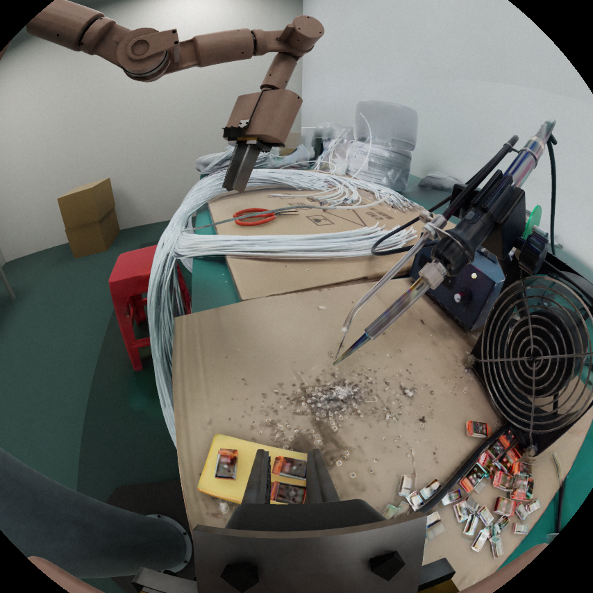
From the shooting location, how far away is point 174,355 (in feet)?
0.64

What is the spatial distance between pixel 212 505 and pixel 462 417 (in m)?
0.19

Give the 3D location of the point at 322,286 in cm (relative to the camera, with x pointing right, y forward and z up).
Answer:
(2.8, 27.5, 1.1)

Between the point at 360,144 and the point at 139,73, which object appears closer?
the point at 139,73

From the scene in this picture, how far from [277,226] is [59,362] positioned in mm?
1454

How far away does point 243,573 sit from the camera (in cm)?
1.5

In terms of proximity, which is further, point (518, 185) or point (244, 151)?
point (244, 151)

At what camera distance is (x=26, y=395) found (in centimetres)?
70.8

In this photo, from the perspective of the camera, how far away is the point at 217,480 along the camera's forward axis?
11.5 centimetres

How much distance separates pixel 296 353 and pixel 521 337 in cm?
18.4

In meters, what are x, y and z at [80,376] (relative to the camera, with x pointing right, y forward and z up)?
(-1.077, 0.904, -0.412)

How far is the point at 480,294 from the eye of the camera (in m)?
0.21

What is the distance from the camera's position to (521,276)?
13.4 cm

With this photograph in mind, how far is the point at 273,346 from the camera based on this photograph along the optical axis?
20.8cm

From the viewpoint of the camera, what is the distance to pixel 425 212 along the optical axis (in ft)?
0.45

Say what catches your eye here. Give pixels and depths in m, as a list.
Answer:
- blue soldering station (462, 266): 0.116 m
- red plastic stool (123, 283): 0.812 m
- black power cord (441, 494): 0.103 m
- black cooling fan (525, 372): 0.132 m

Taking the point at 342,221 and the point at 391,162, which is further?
the point at 391,162

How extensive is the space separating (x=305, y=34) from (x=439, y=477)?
58.2 centimetres
